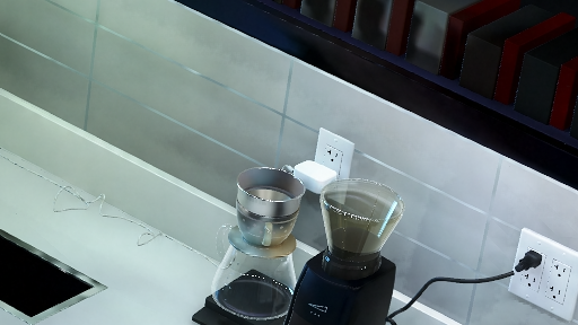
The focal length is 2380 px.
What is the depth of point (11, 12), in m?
4.114
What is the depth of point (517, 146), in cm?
315.6
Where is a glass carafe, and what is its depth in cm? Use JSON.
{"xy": [254, 283], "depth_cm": 378.4}
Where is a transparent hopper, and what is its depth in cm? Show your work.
Pixel: (366, 203)
Edge pixels: (321, 188), (404, 209)
Size in the image = √((404 - 321)² + (209 - 188)²) = 86 px
True size ≈ 12.7 cm
Distance from the camera = focal length × true size / size in the image = 2380 × 12.7 / 86 = 351.5 cm
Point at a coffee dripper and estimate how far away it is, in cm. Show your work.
Pixel: (270, 217)
Edge pixels: (259, 258), (273, 168)
Size in the image = √((273 - 259)² + (258 - 168)²) = 91 px
True size ≈ 15.1 cm
Distance from the camera = focal length × true size / size in the image = 2380 × 15.1 / 91 = 394.9 cm
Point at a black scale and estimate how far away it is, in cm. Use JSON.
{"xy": [211, 317], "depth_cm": 382.6}
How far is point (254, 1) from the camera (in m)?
3.349
